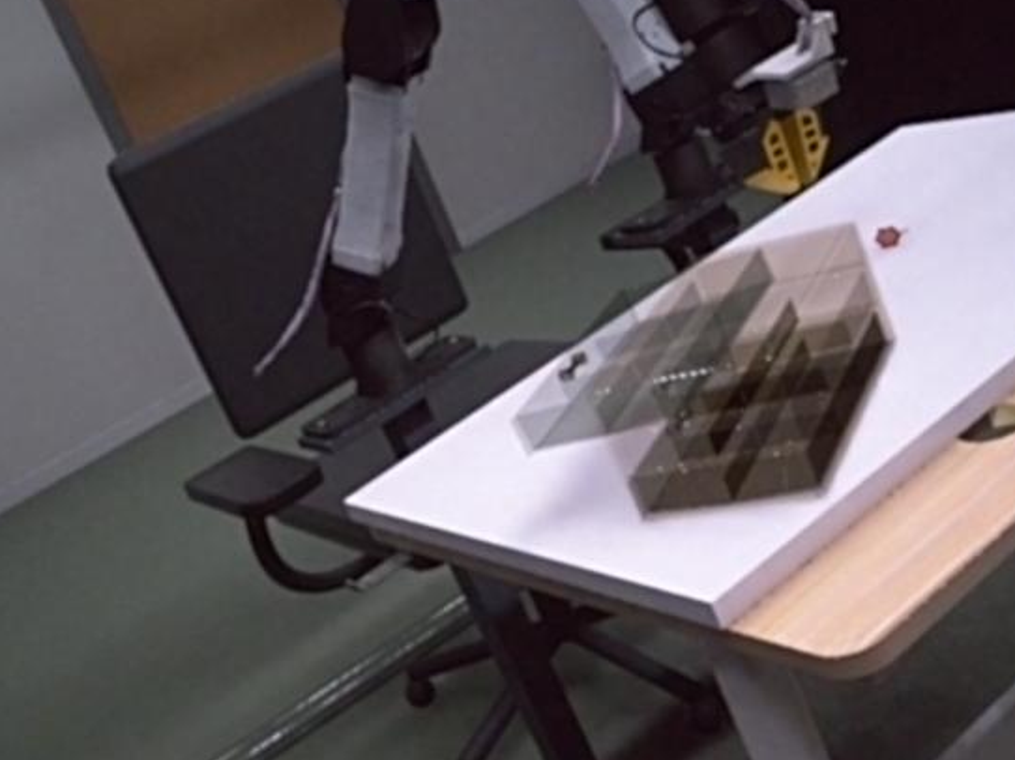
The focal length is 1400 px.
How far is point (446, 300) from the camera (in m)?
2.185
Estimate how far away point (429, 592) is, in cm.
251.4
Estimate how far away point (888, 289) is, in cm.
116.0
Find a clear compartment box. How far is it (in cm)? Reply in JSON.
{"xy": [669, 356], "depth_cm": 93.3}
